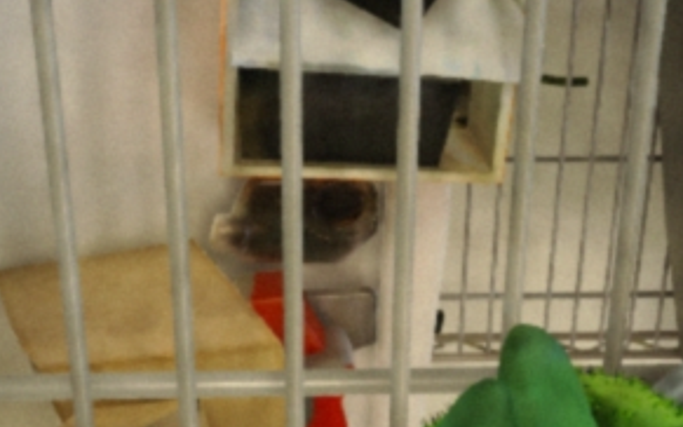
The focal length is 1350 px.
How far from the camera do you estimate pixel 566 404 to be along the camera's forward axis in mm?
131

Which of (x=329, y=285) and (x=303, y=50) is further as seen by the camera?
(x=329, y=285)

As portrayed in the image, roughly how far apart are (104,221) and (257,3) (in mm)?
171

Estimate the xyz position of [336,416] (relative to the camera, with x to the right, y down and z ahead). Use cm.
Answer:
(-0.3, 11.0, 72.6)

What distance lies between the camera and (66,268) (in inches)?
9.37

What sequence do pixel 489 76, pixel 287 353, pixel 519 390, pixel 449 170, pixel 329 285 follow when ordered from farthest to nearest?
pixel 329 285 → pixel 449 170 → pixel 489 76 → pixel 287 353 → pixel 519 390

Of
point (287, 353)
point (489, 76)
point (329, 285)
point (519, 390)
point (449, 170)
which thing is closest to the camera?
point (519, 390)

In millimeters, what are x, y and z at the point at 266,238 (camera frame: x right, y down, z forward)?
(-39, 13, 704)

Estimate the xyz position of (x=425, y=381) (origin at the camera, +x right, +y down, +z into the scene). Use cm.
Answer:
(1.6, 3.2, 25.6)

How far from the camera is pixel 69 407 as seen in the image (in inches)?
24.61

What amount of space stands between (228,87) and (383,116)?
0.073 metres

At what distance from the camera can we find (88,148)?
2.273ft

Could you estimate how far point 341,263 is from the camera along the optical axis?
73.2cm

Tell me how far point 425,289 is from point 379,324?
34mm

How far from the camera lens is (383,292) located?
2.403 feet

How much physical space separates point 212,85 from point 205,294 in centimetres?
10.6

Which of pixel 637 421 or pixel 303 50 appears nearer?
pixel 637 421

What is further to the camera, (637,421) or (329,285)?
(329,285)

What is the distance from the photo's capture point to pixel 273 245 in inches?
27.81

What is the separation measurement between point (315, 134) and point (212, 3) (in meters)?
0.089

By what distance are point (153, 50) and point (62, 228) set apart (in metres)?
0.444

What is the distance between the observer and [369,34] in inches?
23.45

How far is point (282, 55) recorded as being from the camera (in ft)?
0.729
